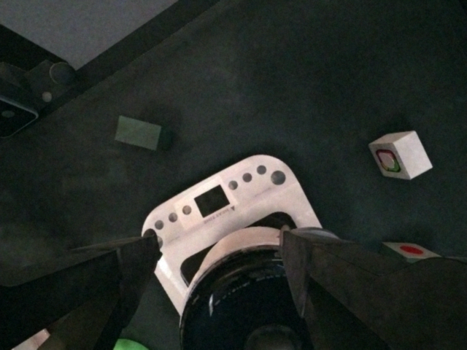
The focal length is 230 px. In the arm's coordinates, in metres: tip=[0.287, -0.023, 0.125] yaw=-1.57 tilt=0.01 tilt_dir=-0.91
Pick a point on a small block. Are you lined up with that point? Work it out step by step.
Small block: pixel (151, 135)
Spot straight below the gripper: (225, 195)
Gap right in the picture: about -0.062 m
Gap up in the picture: about 0.054 m
Picture right, in the arm's axes = (cos(yaw), sin(yaw)) = (cos(-1.57), sin(-1.57)) = (0.001, -1.000)
Picture up, in the arm's axes = (-sin(yaw), cos(yaw)) = (1.000, 0.001)
Move = gap right * picture right + gap up * picture up = -0.062 * (0.001, -1.000) + 0.054 * (1.000, 0.001) = (0.054, 0.062) m
New position = tip + move = (0.287, -0.023) + (0.054, 0.062) = (0.341, 0.039) m
Distance to move = sqrt(0.054^2 + 0.062^2) = 0.082 m
Lined up (within 0.02 m)? 0.082 >= 0.02, so no
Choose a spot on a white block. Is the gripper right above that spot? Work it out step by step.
White block: pixel (400, 158)
Spot straight below the gripper: (225, 195)
Gap right in the picture: about 0.151 m
Gap up in the picture: about 0.033 m
Picture right, in the arm's axes = (cos(yaw), sin(yaw)) = (cos(-1.57), sin(-1.57)) = (0.001, -1.000)
Picture up, in the arm's axes = (-sin(yaw), cos(yaw)) = (1.000, 0.001)
Move = gap right * picture right + gap up * picture up = 0.151 * (0.001, -1.000) + 0.033 * (1.000, 0.001) = (0.033, -0.151) m
New position = tip + move = (0.287, -0.023) + (0.033, -0.151) = (0.320, -0.174) m
Distance to move = sqrt(0.033^2 + (-0.151)^2) = 0.155 m
Lined up (within 0.02 m)? 0.155 >= 0.02, so no
